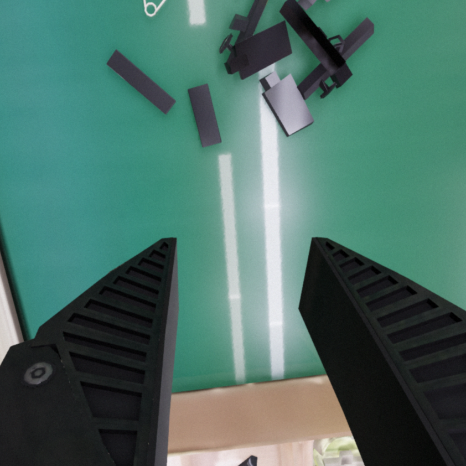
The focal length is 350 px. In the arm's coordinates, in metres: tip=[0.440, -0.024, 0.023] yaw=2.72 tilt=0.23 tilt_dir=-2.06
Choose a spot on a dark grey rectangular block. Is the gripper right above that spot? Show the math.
Dark grey rectangular block: pixel (294, 108)
Going straight down, the gripper lands at: (216, 211)
Offset right in the picture ≈ 0.040 m
Offset up in the picture ≈ 0.056 m
Picture right, in the arm's axes = (cos(yaw), sin(yaw)) = (cos(2.72), sin(2.72)) = (-0.912, 0.409)
Picture up, in the arm's axes = (-sin(yaw), cos(yaw)) = (-0.409, -0.912)
Move = offset right × picture right + offset up × picture up = 0.040 × (-0.912, 0.409) + 0.056 × (-0.409, -0.912) = (-0.059, -0.035) m
Target = tip + move = (0.440, -0.024) + (-0.059, -0.035) = (0.381, -0.059) m
Length of the move = √((-0.059)² + (-0.035)²) = 0.069 m
Lined up (within 0.02 m)? 0.069 ≥ 0.02, so no
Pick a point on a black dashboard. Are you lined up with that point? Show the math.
Black dashboard: pixel (326, 57)
Going straight down, the gripper lands at: (216, 211)
Offset right in the picture ≈ 0.049 m
Offset up in the picture ≈ 0.078 m
Picture right, in the arm's axes = (cos(yaw), sin(yaw)) = (cos(2.72), sin(2.72)) = (-0.912, 0.409)
Picture up, in the arm's axes = (-sin(yaw), cos(yaw)) = (-0.409, -0.912)
Move = offset right × picture right + offset up × picture up = 0.049 × (-0.912, 0.409) + 0.078 × (-0.409, -0.912) = (-0.077, -0.051) m
Target = tip + move = (0.440, -0.024) + (-0.077, -0.051) = (0.363, -0.075) m
Length of the move = √((-0.077)² + (-0.051)²) = 0.092 m
Lined up (within 0.02 m)? 0.092 ≥ 0.02, so no
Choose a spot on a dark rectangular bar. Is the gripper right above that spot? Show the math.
Dark rectangular bar: pixel (201, 118)
Going straight down, the gripper lands at: (216, 211)
Offset right in the picture ≈ -0.010 m
Offset up in the picture ≈ 0.051 m
Picture right, in the arm's axes = (cos(yaw), sin(yaw)) = (cos(2.72), sin(2.72)) = (-0.912, 0.409)
Picture up, in the arm's axes = (-sin(yaw), cos(yaw)) = (-0.409, -0.912)
Move = offset right × picture right + offset up × picture up = -0.010 × (-0.912, 0.409) + 0.051 × (-0.409, -0.912) = (-0.012, -0.051) m
Target = tip + move = (0.440, -0.024) + (-0.012, -0.051) = (0.428, -0.075) m
Length of the move = √((-0.012)² + (-0.051)²) = 0.052 m
Lined up (within 0.02 m)? 0.052 ≥ 0.02, so no
